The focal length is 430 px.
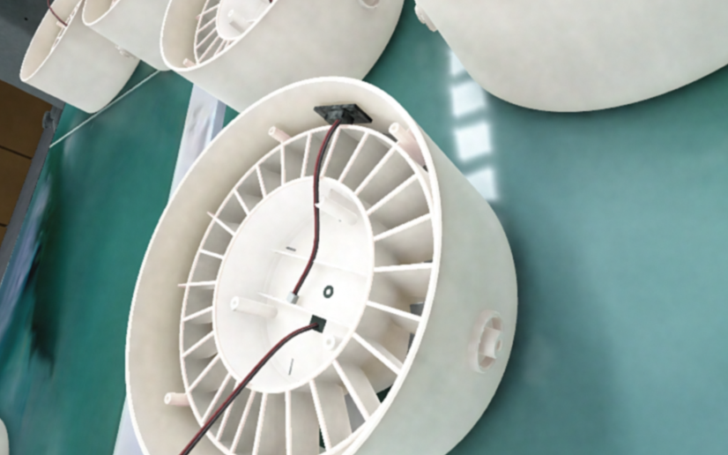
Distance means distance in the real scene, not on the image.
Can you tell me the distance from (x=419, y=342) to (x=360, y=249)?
78 millimetres

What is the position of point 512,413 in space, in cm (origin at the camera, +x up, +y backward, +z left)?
(-6.1, -13.9, -4.9)

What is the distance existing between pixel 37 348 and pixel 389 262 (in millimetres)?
367

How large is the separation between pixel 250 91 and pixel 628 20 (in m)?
0.179

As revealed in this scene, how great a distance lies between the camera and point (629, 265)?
5.25 inches

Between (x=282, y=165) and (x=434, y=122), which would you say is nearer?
(x=282, y=165)

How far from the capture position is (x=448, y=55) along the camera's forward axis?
0.693ft

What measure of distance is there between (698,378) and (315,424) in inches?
4.48

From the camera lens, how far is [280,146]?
18.5cm

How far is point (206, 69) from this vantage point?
0.222 metres

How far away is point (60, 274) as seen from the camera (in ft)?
1.275

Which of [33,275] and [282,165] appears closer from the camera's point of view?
[282,165]

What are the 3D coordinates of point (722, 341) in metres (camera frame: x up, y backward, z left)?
(-0.031, -0.114, -0.098)

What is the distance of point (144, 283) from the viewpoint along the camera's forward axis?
18.4 centimetres

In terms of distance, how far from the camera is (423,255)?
0.469 feet

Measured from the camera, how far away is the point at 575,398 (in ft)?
0.426

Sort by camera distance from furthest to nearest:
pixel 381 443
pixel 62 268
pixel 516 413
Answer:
pixel 62 268, pixel 516 413, pixel 381 443
